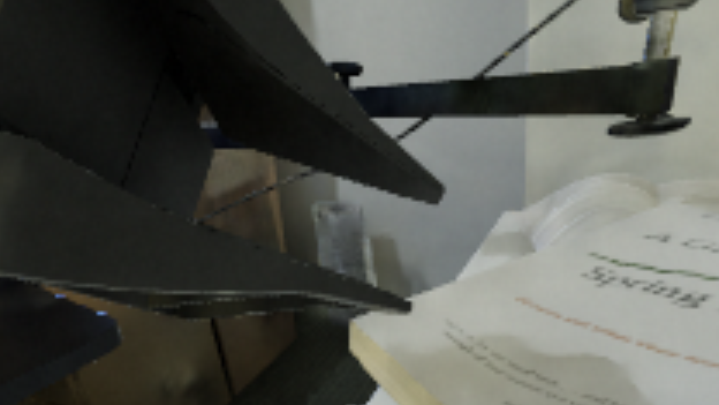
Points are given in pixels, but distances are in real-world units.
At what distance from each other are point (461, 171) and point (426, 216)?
0.19 meters

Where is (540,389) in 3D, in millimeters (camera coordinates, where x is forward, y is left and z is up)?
(162, -55, -62)

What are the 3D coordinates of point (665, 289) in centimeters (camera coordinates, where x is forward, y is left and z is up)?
(21.4, -11.6, -3.8)

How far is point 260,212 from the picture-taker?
1.62 metres

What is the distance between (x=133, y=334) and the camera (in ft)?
3.77

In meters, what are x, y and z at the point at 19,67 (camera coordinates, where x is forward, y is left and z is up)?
(0.085, 0.058, 0.021)

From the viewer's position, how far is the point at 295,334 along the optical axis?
179.3 cm

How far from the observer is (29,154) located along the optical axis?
74 mm

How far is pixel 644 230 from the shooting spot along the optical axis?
27.7cm

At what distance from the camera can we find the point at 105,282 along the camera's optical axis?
0.295 ft

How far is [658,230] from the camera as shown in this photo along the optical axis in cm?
27.7

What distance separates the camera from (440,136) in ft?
5.48

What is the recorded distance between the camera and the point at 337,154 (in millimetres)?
161
